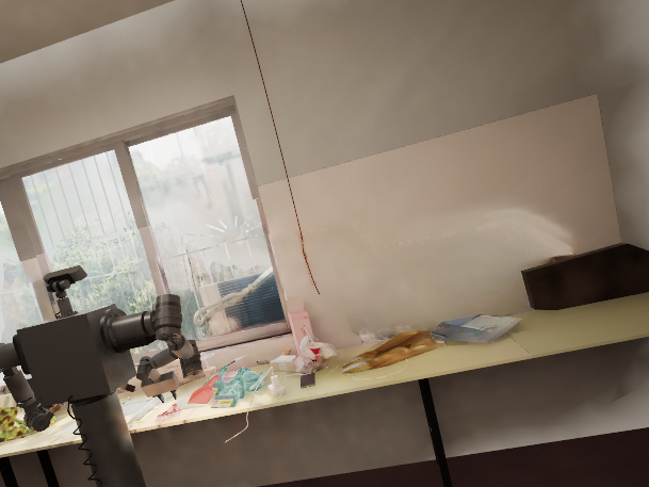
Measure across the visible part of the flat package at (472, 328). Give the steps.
Physical span ≈ 34.9 cm
Edges: (435, 328), (512, 328)
Span in pixels = 512 - 435 = 77 px
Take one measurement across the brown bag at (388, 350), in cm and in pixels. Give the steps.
Physical span ≈ 46.9 cm
Edges: (342, 367), (431, 335)
Span in pixels = sqrt((431 - 342)^2 + (367 - 335)^2) = 95 px
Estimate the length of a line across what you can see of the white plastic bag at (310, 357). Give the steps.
Physical span ≈ 17.7 cm
Edges: (301, 372), (320, 343)
Span in pixels = sqrt((320 - 301)^2 + (372 - 343)^2) = 35 px
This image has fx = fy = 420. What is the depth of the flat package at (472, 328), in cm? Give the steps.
Depth = focal length * physical span / span in pixels = 420 * 34.9 / 77 = 190.4 cm
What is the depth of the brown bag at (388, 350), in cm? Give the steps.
Depth = focal length * physical span / span in pixels = 420 * 46.9 / 95 = 207.3 cm
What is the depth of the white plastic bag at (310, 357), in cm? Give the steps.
Depth = focal length * physical span / span in pixels = 420 * 17.7 / 35 = 212.4 cm
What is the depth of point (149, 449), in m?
2.655
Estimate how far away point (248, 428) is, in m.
2.545
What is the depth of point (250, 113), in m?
2.272
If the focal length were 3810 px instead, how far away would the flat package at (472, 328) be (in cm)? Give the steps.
Depth = focal length * physical span / span in pixels = 3810 * 34.9 / 77 = 1726.9 cm
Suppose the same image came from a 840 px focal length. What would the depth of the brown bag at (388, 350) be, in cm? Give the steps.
Depth = focal length * physical span / span in pixels = 840 * 46.9 / 95 = 414.7 cm
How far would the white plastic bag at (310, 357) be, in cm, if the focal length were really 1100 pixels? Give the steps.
Depth = focal length * physical span / span in pixels = 1100 * 17.7 / 35 = 556.3 cm
